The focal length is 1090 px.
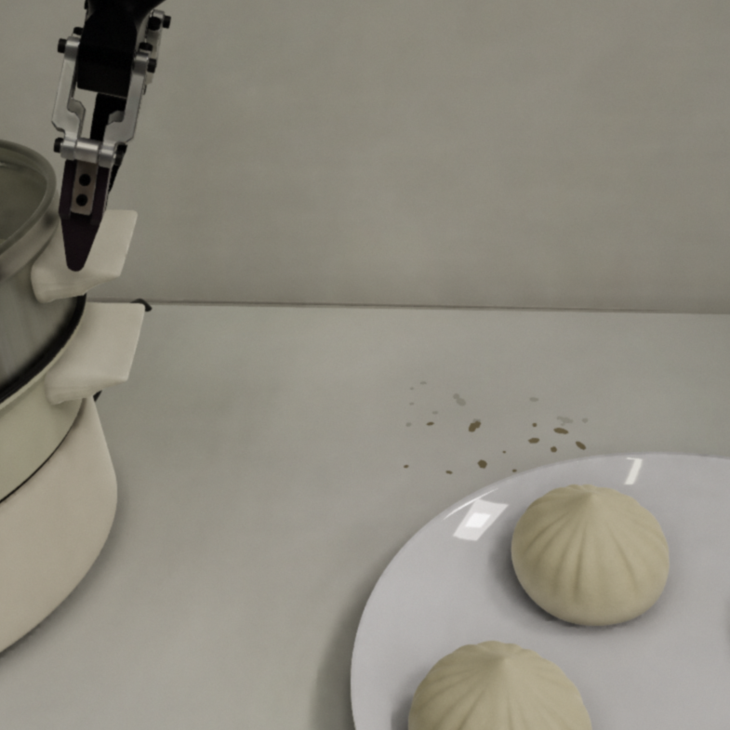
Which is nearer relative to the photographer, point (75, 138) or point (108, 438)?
point (75, 138)

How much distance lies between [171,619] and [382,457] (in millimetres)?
174

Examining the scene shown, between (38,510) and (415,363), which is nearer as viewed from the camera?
(38,510)

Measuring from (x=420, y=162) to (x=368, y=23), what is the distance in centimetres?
10.8

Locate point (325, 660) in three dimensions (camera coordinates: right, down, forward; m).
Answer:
(-0.021, 0.148, 0.560)

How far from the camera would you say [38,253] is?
0.538 m

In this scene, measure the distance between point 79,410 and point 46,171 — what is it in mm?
137

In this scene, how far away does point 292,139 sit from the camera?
0.802 m

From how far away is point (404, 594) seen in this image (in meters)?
0.563

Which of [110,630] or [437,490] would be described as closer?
[110,630]

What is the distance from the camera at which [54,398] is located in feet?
1.848

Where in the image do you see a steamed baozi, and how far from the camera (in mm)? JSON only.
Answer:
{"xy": [487, 710], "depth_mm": 461}

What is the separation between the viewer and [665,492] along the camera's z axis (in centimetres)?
62.0

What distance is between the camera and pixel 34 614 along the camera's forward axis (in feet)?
1.911

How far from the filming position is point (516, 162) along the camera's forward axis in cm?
77.8

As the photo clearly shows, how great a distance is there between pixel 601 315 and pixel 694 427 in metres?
0.148

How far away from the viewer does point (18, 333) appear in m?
0.525

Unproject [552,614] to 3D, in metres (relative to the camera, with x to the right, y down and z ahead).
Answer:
(0.092, 0.123, 0.558)
